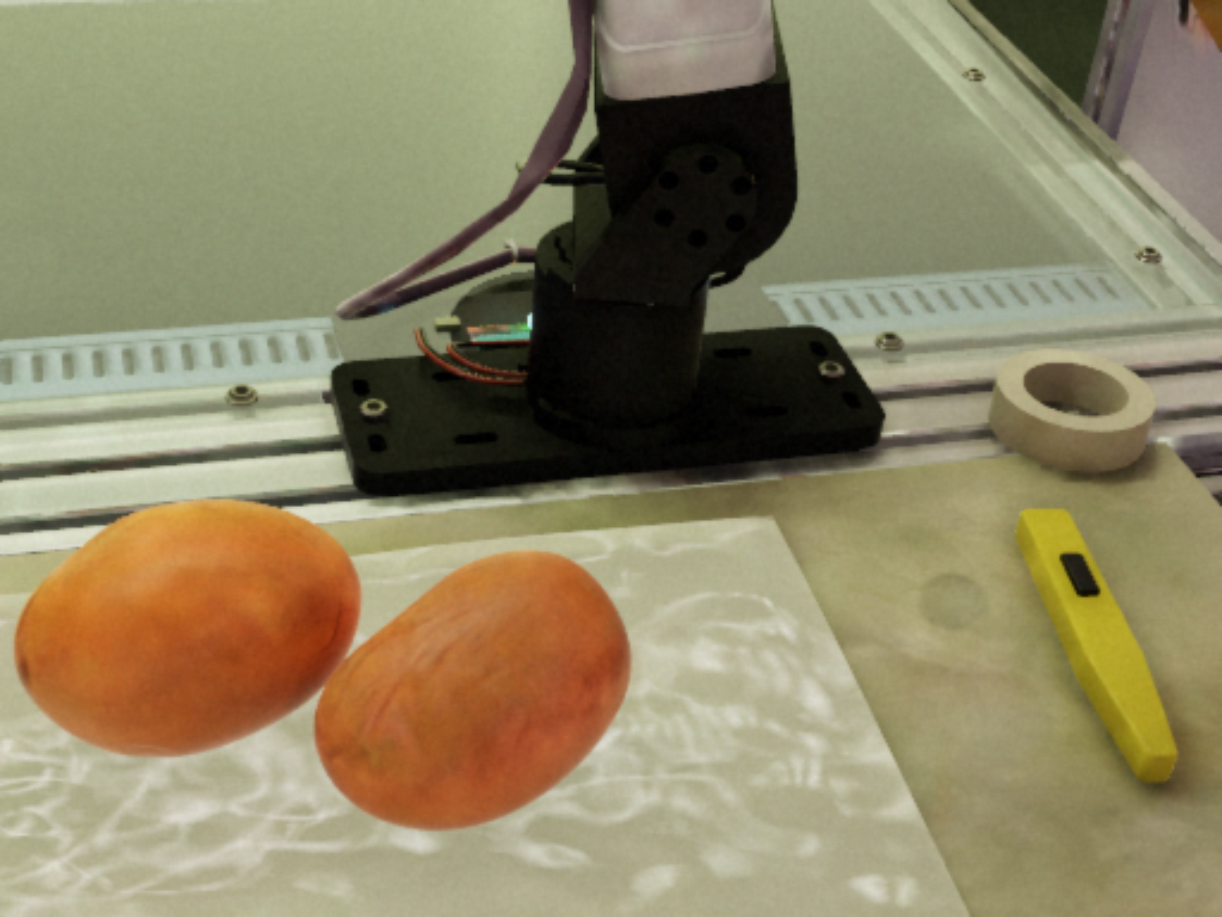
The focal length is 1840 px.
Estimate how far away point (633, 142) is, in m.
0.588
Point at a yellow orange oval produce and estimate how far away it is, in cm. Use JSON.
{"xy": [94, 650], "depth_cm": 47.5}
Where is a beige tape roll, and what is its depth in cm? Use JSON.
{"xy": [1015, 414], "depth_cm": 68.9}
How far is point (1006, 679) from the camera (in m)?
0.592
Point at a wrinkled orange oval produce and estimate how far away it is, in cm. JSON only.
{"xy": [538, 626], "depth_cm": 49.9}
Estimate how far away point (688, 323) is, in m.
0.644
